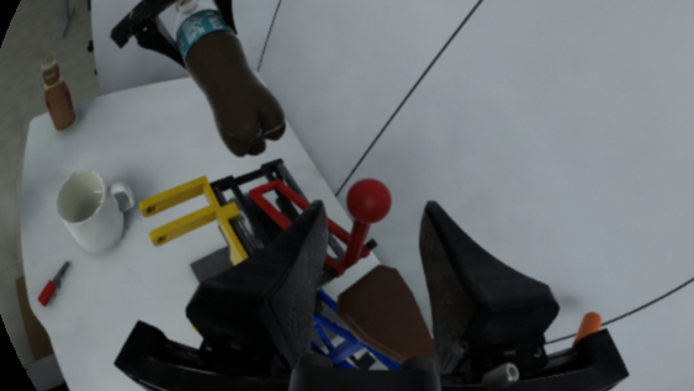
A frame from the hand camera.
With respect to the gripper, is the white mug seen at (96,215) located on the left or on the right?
left
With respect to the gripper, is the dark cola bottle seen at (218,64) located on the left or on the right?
left
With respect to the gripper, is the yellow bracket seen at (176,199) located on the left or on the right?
left
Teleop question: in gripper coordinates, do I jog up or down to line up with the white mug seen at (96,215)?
down
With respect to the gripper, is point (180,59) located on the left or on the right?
left
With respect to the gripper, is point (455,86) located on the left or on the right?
right
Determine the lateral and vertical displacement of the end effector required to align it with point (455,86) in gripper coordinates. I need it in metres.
right: 0.093 metres; up: 0.025 metres
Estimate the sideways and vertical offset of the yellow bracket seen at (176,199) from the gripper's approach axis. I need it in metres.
left: 0.171 metres; down: 0.033 metres
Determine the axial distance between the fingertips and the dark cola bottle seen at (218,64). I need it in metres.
about 0.126 metres
